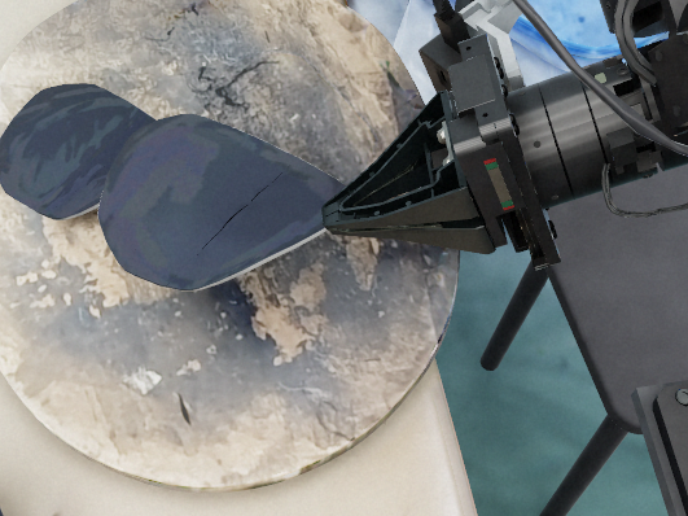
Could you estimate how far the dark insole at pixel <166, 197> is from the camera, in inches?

20.1 inches

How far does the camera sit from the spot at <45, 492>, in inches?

20.4 inches

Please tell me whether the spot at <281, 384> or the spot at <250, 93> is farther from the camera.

the spot at <250, 93>

